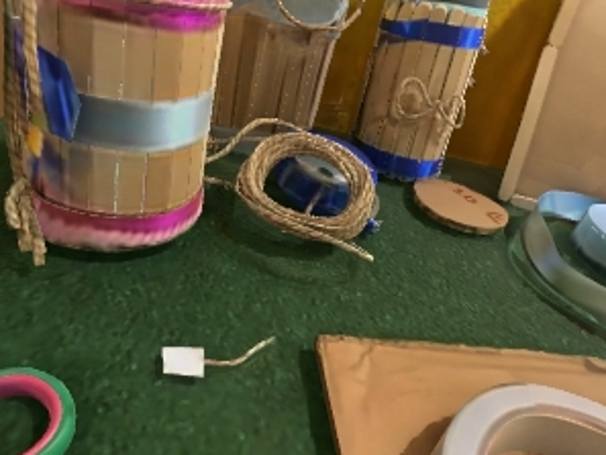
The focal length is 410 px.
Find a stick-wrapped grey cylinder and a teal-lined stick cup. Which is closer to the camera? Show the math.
Stick-wrapped grey cylinder: at (394, 133), depth ≈ 28.8 cm
Teal-lined stick cup: at (92, 86), depth ≈ 14.3 cm
Comparison: 14.3 < 28.8
Answer: teal-lined stick cup
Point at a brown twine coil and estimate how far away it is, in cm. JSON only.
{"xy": [296, 139], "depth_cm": 23.5}
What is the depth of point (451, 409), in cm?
14.1
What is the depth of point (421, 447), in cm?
12.7
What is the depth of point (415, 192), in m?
0.28
